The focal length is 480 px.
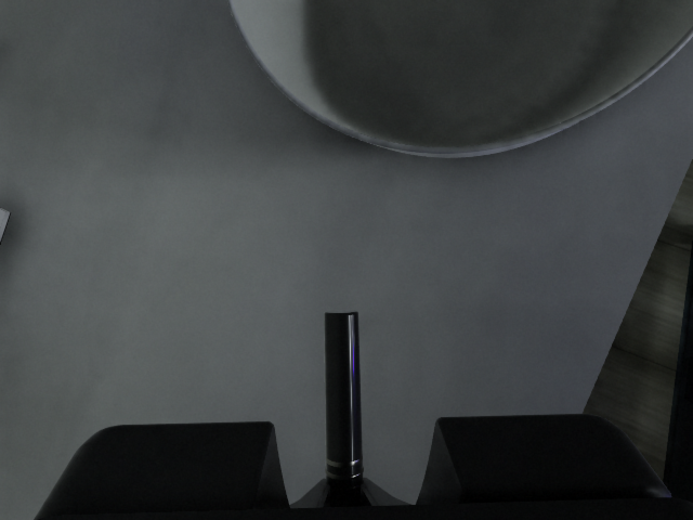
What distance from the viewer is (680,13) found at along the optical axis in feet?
0.51

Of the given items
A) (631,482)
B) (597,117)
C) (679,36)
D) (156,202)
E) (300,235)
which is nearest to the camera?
(631,482)

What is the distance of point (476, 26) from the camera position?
0.21 meters

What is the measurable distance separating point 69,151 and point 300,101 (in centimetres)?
17.8

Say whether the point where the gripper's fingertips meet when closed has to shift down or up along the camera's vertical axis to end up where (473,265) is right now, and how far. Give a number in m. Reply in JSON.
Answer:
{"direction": "up", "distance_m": 0.071}

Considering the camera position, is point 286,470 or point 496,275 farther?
point 286,470

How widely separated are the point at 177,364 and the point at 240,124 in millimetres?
130

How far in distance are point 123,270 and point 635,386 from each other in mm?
1022

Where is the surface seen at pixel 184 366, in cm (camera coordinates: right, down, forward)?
(-8.5, 5.6, 25.1)

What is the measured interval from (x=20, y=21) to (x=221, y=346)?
0.751 ft

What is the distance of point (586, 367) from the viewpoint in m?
0.20

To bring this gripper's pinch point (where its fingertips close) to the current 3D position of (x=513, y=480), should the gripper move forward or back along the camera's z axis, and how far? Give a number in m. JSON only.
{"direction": "back", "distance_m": 0.108}

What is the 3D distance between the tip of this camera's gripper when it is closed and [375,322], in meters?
0.09

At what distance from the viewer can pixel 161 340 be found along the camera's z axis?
25.5 cm

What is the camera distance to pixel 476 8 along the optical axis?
8.32 inches

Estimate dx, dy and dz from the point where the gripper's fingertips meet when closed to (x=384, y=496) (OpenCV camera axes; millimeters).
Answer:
(10, -16, -36)

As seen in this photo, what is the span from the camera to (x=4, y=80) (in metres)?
0.28

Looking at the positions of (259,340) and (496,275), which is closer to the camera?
(496,275)

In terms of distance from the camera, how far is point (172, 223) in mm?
254

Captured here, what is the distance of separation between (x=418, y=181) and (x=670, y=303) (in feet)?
3.13

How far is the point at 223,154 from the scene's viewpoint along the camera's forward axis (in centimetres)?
24.7

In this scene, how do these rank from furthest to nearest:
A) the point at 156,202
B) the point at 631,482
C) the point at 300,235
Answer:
the point at 156,202 → the point at 300,235 → the point at 631,482

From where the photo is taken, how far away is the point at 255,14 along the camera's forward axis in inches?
7.30

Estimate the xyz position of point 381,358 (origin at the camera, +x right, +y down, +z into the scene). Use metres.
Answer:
(0.017, 0.046, 0.224)

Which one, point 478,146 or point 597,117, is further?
point 597,117

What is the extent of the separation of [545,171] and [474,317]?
0.07m

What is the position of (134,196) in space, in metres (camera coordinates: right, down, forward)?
(-0.115, -0.035, 0.260)
